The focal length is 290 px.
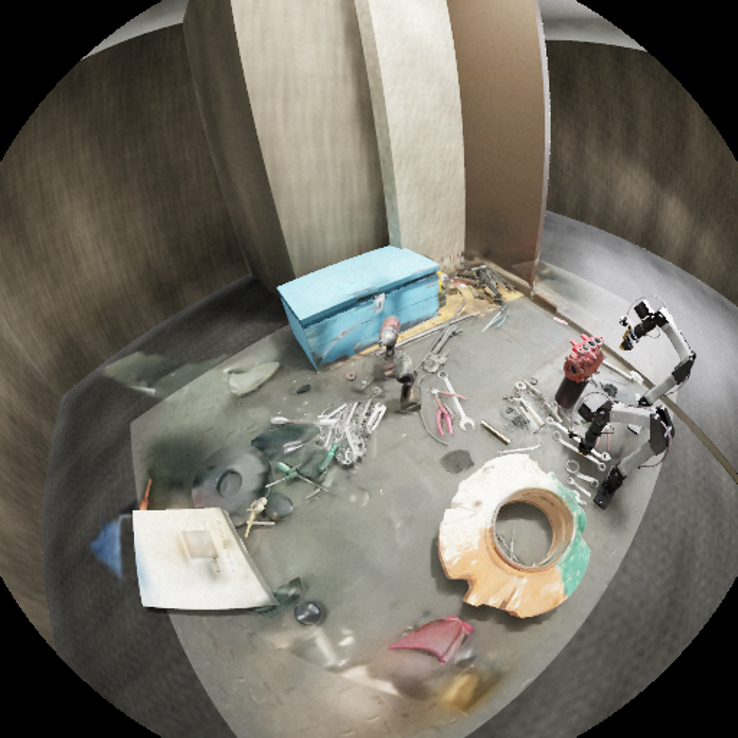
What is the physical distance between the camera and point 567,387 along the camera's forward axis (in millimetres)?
1077

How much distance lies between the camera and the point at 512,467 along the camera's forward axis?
0.870 m

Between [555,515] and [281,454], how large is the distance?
1.095m

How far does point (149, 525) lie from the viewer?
0.871 meters

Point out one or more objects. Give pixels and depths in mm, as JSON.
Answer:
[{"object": "dark grey disc", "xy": [208, 487], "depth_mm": 1060}, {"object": "dark red curved fragment", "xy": [444, 647], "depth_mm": 563}, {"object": "dark round stand", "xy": [570, 399], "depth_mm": 1094}, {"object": "cordless impact wrench", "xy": [389, 326], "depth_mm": 1255}]

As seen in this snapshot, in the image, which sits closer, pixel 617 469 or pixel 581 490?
pixel 617 469

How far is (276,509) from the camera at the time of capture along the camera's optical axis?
38.50 inches

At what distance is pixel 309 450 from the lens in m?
1.152

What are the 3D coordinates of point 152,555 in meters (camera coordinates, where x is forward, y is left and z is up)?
(0.782, 0.888, -0.764)

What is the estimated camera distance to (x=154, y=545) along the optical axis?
813 mm

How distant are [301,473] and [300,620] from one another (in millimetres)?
583

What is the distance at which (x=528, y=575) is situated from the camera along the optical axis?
23.68 inches

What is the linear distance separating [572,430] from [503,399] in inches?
14.68

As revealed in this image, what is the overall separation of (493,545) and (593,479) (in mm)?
568

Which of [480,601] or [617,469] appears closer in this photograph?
[480,601]

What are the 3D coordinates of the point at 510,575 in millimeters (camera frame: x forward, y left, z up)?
(617, -407, -592)

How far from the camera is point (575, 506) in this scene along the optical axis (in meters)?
0.719

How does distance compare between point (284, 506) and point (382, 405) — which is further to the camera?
point (382, 405)
